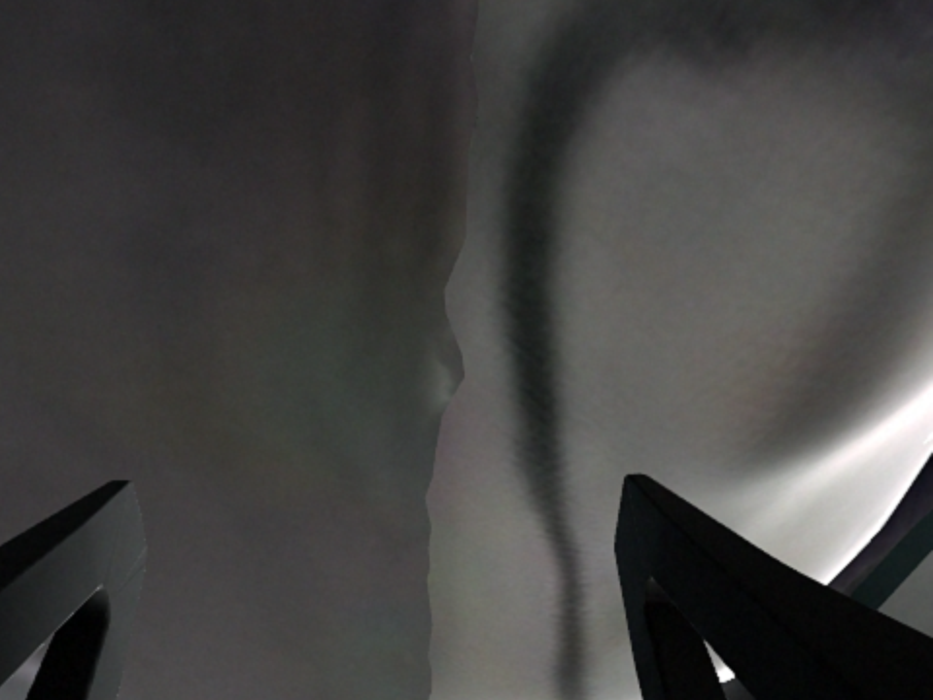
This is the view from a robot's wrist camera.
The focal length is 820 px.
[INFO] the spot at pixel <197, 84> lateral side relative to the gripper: left
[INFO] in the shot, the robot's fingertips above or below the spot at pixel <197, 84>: below
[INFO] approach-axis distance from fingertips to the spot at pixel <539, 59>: 46 millimetres
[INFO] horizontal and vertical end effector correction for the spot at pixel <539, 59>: right by 26 millimetres; up by 54 millimetres
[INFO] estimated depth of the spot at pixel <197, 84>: 131 millimetres
